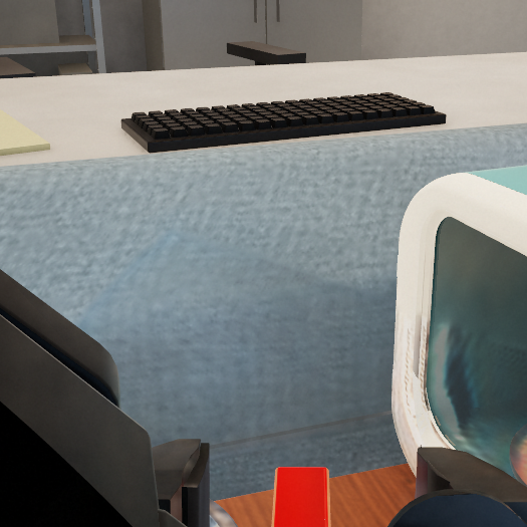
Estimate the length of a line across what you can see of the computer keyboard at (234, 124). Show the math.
Physical size ≈ 35.7 cm
Opposite edges: (127, 134), (433, 107)
Size in pixels = √((433 − 127)² + (134 − 107)²) = 307 px
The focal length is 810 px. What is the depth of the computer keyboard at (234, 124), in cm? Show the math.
Depth = focal length × physical size ÷ size in pixels = 810 × 35.7 ÷ 307 = 94.2 cm
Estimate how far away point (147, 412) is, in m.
0.43
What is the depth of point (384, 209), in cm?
48.1
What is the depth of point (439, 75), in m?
1.31
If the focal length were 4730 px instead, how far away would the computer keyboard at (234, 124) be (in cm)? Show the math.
Depth = focal length × physical size ÷ size in pixels = 4730 × 35.7 ÷ 307 = 550.0 cm
